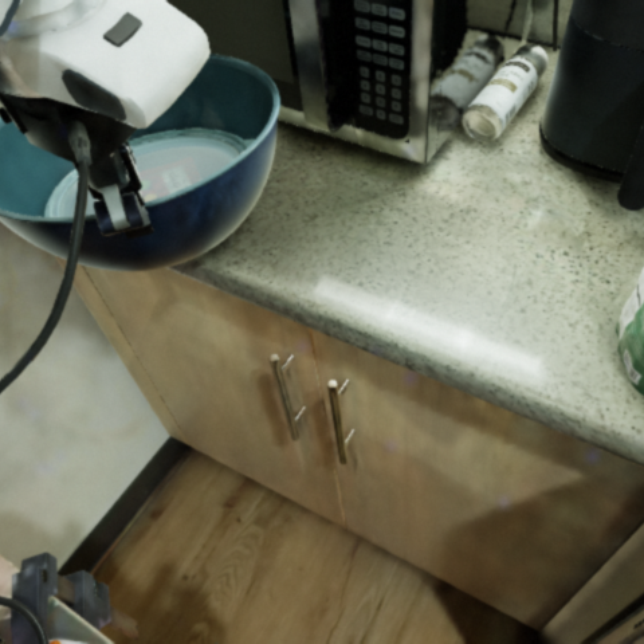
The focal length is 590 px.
1. Tell me how wide the white can is.
a: 50 mm
b: 25 mm
a: 50 mm
